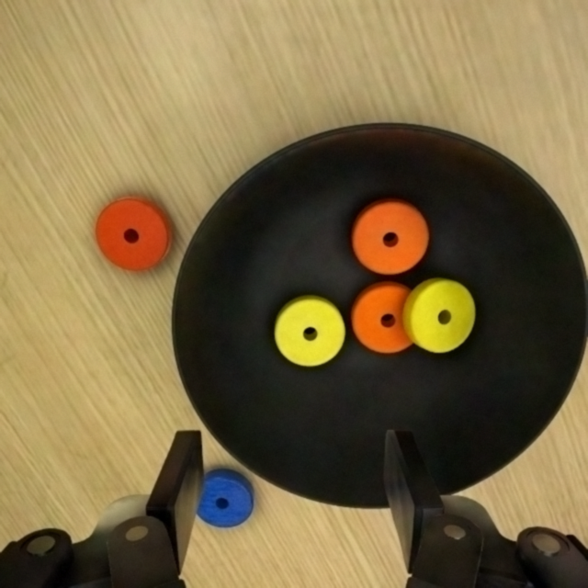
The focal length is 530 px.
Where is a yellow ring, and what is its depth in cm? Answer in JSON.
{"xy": [324, 335], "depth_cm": 27.8}
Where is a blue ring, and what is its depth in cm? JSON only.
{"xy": [235, 500], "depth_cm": 32.0}
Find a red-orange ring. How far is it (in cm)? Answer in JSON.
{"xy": [111, 220], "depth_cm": 26.8}
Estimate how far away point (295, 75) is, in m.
0.252
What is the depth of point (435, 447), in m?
0.267
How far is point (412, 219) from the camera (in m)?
0.255
